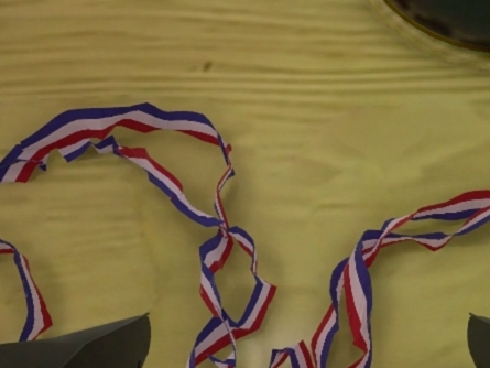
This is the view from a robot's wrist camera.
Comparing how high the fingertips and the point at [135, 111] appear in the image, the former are lower.
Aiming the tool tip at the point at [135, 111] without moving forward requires 2.3 inches left and 1.7 inches up.
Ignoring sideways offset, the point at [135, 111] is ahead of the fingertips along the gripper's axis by 3.8 inches.
